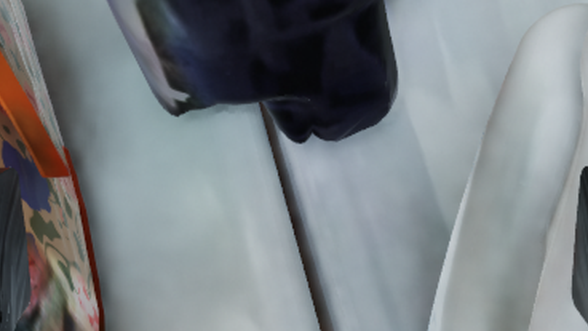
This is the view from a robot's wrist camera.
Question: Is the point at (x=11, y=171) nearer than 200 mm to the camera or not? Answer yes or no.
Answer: yes

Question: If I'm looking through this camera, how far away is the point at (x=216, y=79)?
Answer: Measured from the camera, the point at (x=216, y=79) is 448 mm away.

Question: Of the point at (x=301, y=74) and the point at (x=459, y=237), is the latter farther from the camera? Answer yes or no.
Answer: no

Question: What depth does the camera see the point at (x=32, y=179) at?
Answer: The point at (x=32, y=179) has a depth from the camera of 422 mm.

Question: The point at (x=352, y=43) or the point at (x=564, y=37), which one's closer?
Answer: Between the point at (x=564, y=37) and the point at (x=352, y=43), the lens is nearest to the point at (x=564, y=37).

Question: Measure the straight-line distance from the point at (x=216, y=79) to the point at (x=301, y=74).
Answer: The point at (x=216, y=79) and the point at (x=301, y=74) are 53 mm apart.

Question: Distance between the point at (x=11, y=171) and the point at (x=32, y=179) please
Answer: Taking depth into account, the point at (x=11, y=171) and the point at (x=32, y=179) are 334 mm apart.

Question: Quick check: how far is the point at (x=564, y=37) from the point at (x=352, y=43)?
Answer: From the point at (x=564, y=37) to the point at (x=352, y=43) it is 196 mm.

